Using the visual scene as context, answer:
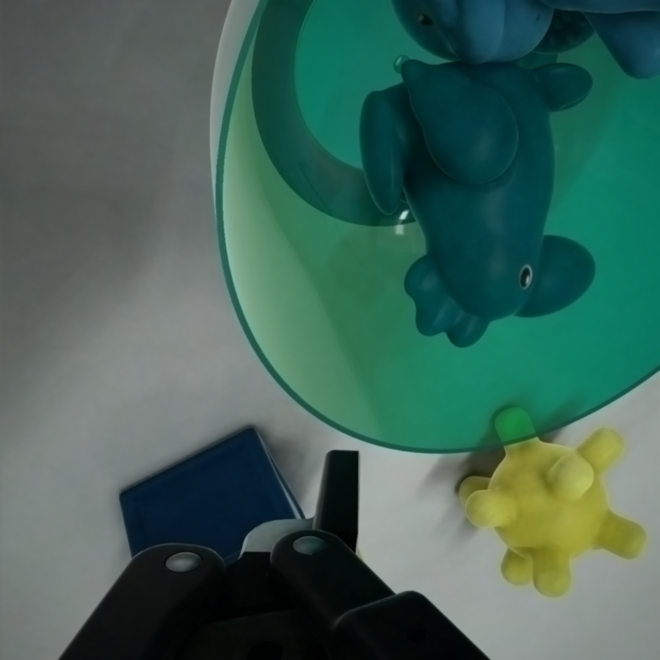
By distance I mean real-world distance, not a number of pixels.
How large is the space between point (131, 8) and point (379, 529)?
0.238 meters

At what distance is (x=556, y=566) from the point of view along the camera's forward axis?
0.289 m

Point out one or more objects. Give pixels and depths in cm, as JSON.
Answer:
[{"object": "dark teal animal toy", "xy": [479, 180], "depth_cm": 18.8}, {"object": "yellow spiky toy", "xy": [540, 484], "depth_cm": 29.7}]

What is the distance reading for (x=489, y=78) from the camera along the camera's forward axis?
0.190m

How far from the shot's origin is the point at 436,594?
387 mm

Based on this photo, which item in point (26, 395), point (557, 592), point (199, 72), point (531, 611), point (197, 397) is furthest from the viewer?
point (531, 611)

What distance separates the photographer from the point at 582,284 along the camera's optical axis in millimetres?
212

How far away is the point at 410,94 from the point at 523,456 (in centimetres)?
17.6

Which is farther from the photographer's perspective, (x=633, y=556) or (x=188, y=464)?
(x=633, y=556)

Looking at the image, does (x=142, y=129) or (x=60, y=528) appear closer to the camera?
(x=142, y=129)

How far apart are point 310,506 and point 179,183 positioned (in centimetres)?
15.4

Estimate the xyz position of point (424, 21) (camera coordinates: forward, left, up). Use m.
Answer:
(0.183, -0.023, 0.075)

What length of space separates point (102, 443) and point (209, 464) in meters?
0.038

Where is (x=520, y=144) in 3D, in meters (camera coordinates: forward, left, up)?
(0.193, -0.049, 0.047)

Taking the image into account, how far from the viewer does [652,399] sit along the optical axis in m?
0.362

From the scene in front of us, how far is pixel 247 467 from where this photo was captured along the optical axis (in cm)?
26.3

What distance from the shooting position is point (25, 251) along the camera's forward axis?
211 mm

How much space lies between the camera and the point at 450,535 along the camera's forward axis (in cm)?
36.2
